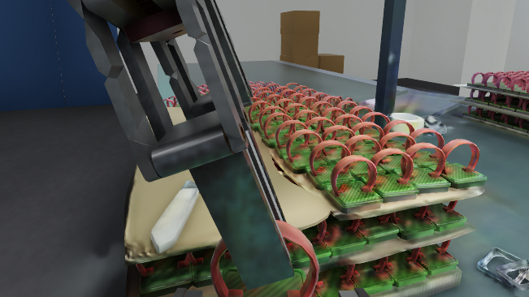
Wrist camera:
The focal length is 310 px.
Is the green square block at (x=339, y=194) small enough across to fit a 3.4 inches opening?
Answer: yes
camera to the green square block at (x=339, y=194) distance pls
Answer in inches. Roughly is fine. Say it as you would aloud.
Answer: twelve inches
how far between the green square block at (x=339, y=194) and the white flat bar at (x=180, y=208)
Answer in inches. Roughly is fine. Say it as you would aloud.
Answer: six inches
